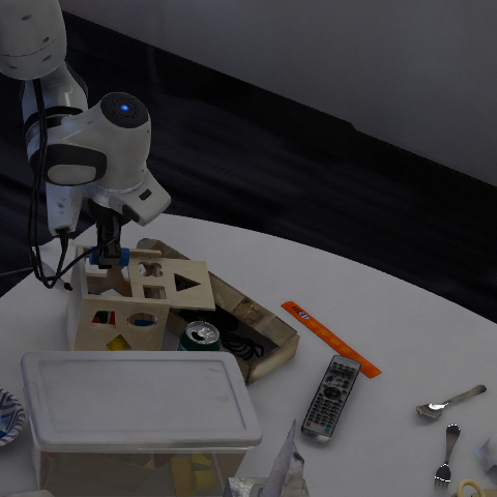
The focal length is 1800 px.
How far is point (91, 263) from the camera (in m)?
2.814
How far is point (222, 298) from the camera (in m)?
2.870
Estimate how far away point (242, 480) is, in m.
2.511
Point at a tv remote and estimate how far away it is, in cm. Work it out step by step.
Position in the image: (322, 402)
Opposite edges: (316, 392), (344, 404)
Apparent size = sqrt((344 - 316)^2 + (404 - 392)^2) = 30 px
True size: about 5.0 cm
Distance from the camera = focal length * true size / apparent size = 1800 * 5.0 / 30 = 300.0 cm
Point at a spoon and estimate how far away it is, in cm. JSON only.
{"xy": [434, 411], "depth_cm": 290.9}
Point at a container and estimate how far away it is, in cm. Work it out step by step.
Position in the image: (200, 390)
Opposite edges: (24, 400), (251, 400)
Apparent size = 251 - 24 = 227 px
True size: about 33.9 cm
Distance from the camera = focal length * true size / apparent size = 1800 * 33.9 / 227 = 268.8 cm
